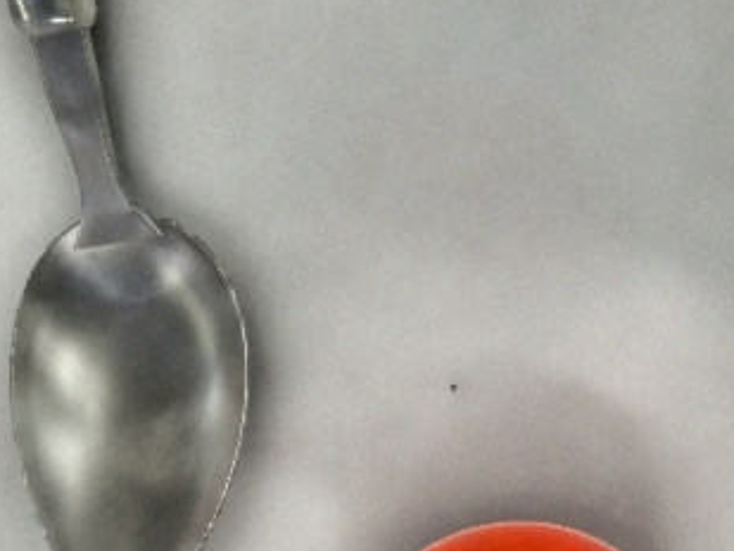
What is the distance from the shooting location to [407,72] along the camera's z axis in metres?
0.165

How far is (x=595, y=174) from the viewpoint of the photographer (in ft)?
0.540

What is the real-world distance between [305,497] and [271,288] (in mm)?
41

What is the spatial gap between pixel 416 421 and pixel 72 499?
0.195 feet

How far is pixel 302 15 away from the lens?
0.165 metres

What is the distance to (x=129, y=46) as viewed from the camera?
0.171 meters

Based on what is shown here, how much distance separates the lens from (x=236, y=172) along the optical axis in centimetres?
17.3

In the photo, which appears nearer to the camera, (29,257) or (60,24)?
(60,24)

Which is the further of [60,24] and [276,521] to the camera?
[276,521]

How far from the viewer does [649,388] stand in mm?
173

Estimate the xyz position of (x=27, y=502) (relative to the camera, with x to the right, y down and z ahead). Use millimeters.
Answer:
(-62, 42, 194)

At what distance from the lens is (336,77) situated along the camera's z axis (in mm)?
167

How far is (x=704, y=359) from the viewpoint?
17.0 cm

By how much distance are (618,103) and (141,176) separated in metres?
0.086

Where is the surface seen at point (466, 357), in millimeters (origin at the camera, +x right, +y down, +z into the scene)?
(19, 15, 176)

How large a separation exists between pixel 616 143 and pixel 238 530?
0.102 meters
